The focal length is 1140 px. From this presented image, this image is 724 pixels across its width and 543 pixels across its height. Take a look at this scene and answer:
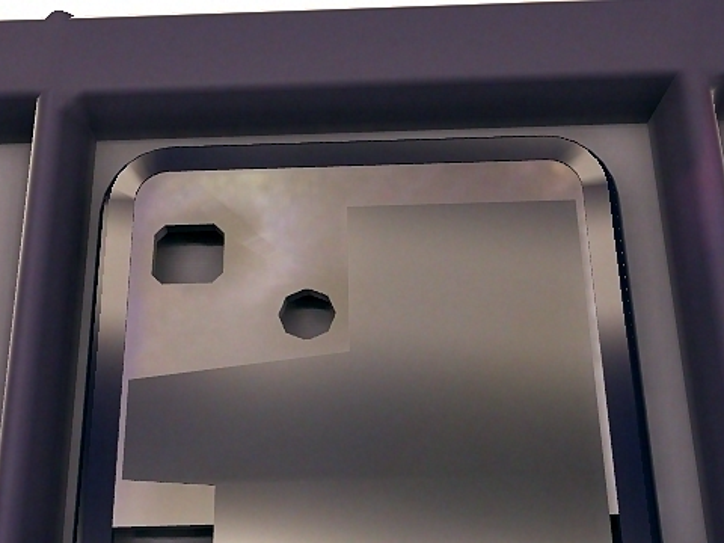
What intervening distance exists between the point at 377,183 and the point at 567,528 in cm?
5.3

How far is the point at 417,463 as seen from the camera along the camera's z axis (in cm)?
14.2

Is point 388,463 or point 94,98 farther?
point 94,98

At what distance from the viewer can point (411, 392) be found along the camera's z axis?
0.477 ft

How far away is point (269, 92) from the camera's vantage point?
163mm

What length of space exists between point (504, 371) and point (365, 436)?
0.020 m

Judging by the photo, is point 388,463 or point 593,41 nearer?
point 388,463

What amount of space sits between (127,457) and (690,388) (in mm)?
73

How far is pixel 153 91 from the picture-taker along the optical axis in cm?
16.3

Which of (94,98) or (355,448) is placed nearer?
(355,448)

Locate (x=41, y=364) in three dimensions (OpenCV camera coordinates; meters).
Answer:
(-0.041, 0.012, 0.147)

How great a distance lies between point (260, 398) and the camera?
14.6 cm

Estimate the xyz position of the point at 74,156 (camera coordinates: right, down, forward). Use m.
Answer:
(-0.041, -0.016, 0.163)

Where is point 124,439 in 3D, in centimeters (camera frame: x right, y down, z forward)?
(-3.0, 2.1, 14.4)

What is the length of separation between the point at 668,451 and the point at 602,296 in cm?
2.2

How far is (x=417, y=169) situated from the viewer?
0.159m

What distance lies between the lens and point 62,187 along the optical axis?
0.158 meters

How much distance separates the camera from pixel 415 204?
157 millimetres

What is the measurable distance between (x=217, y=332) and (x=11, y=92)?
48 mm

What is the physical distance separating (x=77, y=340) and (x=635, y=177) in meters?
0.082

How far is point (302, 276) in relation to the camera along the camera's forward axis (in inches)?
6.01
